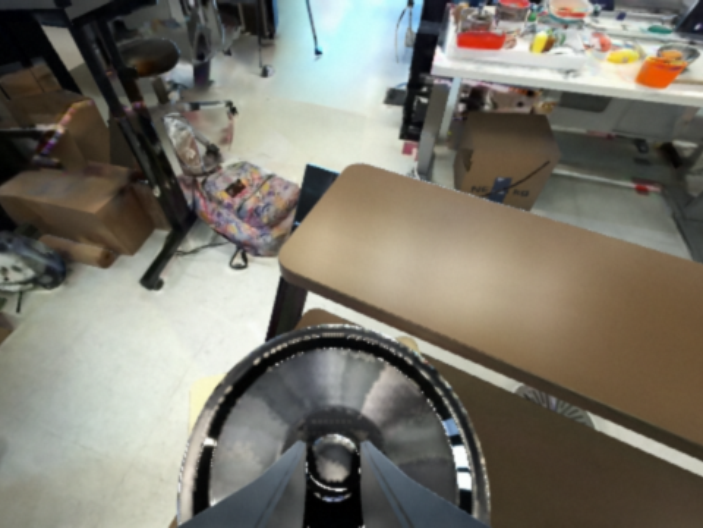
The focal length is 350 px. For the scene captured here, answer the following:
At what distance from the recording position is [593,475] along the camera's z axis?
0.971 feet

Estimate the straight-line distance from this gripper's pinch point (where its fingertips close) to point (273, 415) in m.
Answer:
0.024

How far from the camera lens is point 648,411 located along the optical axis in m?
0.203

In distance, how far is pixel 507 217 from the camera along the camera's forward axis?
0.976ft

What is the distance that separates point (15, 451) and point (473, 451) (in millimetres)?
1300

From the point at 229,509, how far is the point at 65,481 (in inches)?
46.94

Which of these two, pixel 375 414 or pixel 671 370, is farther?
pixel 671 370

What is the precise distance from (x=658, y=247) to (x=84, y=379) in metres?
2.105

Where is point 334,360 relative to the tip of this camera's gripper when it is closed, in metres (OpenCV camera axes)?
(0.000, -0.022, 0.024)

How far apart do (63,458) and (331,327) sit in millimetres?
1174

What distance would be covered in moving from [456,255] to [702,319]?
159 millimetres

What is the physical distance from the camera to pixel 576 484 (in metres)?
0.291

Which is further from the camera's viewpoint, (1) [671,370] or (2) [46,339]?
(2) [46,339]

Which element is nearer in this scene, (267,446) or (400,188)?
(267,446)

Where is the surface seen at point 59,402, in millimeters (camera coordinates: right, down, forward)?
(-854, 404, 973)

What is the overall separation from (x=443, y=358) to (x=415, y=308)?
3.111 ft

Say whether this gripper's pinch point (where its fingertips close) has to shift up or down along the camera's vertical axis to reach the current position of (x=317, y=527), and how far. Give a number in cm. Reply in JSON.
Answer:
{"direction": "down", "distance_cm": 1.9}

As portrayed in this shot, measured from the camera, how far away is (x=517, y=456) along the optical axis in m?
0.301

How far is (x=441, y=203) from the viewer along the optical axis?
306 mm

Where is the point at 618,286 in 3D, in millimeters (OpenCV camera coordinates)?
(187, 16, 257)

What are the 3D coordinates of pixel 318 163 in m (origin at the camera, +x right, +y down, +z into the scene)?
(-0.169, -0.499, 1.733)

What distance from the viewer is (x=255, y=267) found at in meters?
1.310

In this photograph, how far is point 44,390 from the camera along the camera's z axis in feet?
3.253

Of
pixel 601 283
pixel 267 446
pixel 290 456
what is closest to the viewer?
pixel 290 456

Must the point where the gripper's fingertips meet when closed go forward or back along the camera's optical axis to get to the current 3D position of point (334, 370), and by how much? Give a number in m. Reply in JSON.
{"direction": "forward", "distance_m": 0.021}

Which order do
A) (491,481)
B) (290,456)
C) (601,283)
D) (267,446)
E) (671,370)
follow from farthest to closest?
(491,481) > (601,283) > (671,370) > (267,446) > (290,456)

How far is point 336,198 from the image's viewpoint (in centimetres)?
30.3
